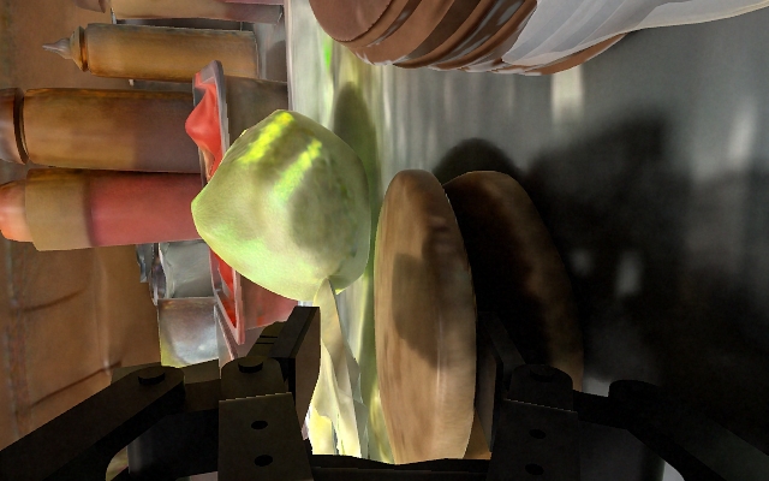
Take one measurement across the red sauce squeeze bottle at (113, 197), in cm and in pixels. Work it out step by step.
True span ≈ 7.3 cm
Opposite edges: (113, 169), (114, 245)
Apparent span = √((114 − 113)² + (245 − 169)²) = 76 px
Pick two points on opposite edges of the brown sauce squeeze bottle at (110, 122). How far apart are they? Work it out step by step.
True span ≈ 7.4 cm
Opposite edges: (109, 169), (111, 89)
Apparent span = √((111 − 109)² + (169 − 89)²) = 80 px
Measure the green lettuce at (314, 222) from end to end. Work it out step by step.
True span ≈ 8.4 cm
Opposite edges: (223, 158), (367, 259)
Apparent span = √((367 − 223)² + (259 − 158)²) = 176 px
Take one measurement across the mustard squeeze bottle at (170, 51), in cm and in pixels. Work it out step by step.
True span ≈ 5.3 cm
Opposite edges: (169, 82), (172, 27)
Apparent span = √((172 − 169)² + (82 − 27)²) = 55 px
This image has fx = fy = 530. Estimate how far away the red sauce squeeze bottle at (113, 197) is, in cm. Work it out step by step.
Depth = focal length × true span ÷ apparent span = 530 × 7.3 ÷ 76 = 50.9 cm
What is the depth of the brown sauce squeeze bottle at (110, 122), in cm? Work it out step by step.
Depth = focal length × true span ÷ apparent span = 530 × 7.4 ÷ 80 = 49.0 cm
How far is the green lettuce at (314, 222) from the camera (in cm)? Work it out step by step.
Depth = focal length × true span ÷ apparent span = 530 × 8.4 ÷ 176 = 25.3 cm
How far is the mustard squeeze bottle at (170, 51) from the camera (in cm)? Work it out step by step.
Depth = focal length × true span ÷ apparent span = 530 × 5.3 ÷ 55 = 51.1 cm
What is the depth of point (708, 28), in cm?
10.4
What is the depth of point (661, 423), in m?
0.094
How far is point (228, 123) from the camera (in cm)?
35.8
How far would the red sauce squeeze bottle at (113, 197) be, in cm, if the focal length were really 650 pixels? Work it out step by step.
Depth = focal length × true span ÷ apparent span = 650 × 7.3 ÷ 76 = 62.4 cm
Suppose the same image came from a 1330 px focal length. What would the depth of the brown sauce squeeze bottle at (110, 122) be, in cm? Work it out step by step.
Depth = focal length × true span ÷ apparent span = 1330 × 7.4 ÷ 80 = 123.0 cm
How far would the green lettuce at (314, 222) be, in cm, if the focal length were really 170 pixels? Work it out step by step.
Depth = focal length × true span ÷ apparent span = 170 × 8.4 ÷ 176 = 8.1 cm
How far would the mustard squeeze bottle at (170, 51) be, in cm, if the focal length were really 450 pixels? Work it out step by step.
Depth = focal length × true span ÷ apparent span = 450 × 5.3 ÷ 55 = 43.4 cm
